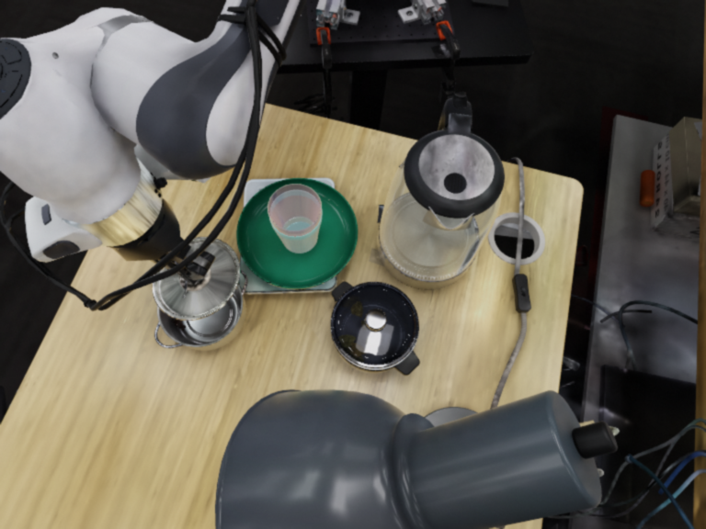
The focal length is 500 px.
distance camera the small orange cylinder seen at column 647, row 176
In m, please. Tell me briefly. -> Approximately 1.679 m.
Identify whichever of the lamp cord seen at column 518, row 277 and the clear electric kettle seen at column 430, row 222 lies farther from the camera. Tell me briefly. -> The lamp cord is the farther one.
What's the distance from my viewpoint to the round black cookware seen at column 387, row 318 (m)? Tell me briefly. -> It's about 0.695 m away.
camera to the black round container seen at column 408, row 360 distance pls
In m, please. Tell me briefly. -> Depth: 0.696 m.
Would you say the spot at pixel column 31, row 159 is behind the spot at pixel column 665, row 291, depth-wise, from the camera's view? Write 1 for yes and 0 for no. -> 0
